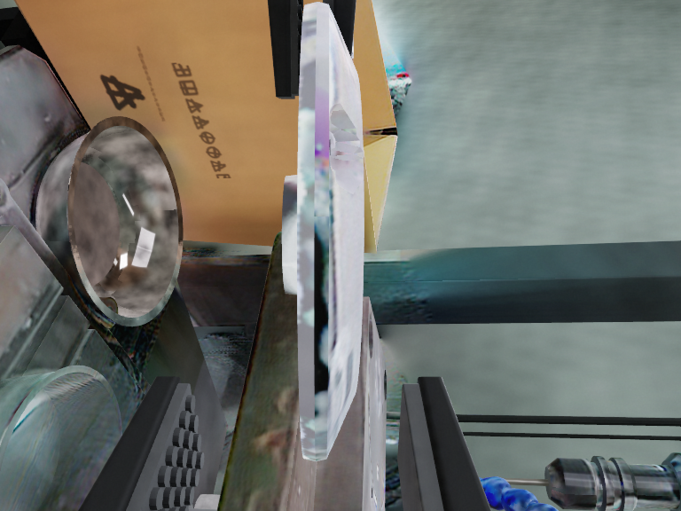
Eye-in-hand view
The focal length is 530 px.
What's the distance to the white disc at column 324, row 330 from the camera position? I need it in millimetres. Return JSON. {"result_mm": 112}
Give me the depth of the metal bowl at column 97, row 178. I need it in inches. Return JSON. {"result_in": 24.1}
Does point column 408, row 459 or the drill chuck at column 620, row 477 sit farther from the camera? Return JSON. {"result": "drill chuck at column 620, row 477"}
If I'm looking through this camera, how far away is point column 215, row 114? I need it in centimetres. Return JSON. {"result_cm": 59.7}
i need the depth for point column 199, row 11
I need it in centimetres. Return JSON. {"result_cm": 51.4}
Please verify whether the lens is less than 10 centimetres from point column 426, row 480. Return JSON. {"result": true}
